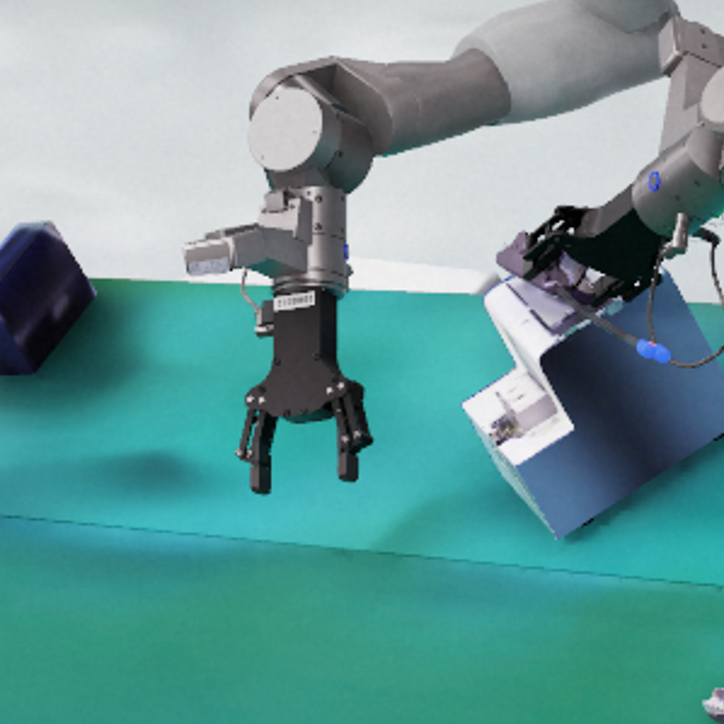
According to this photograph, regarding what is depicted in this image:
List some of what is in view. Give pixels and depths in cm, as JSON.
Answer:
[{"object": "small dark box", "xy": [42, 286], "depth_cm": 430.5}]

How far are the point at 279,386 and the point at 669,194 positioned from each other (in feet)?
1.53

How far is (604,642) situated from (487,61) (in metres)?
0.52

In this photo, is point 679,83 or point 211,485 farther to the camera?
point 211,485

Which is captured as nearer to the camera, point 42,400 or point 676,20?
point 676,20

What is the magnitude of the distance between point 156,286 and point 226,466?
33.9cm

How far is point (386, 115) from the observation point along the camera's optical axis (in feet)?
12.49

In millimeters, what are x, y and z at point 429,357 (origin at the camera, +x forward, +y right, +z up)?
(4011, 55, 4)

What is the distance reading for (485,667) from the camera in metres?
3.63

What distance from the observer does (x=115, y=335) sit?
4.29 m

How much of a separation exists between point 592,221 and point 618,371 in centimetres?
19.6

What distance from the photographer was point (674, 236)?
11.131 ft

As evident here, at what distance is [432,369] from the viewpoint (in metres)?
3.99

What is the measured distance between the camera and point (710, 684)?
137.32 inches

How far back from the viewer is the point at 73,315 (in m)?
4.33

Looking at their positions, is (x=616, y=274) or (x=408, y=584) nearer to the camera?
(x=616, y=274)

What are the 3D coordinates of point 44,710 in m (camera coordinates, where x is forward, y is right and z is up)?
(3.866, -0.246, -0.270)

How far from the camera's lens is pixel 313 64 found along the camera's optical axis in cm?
382.3
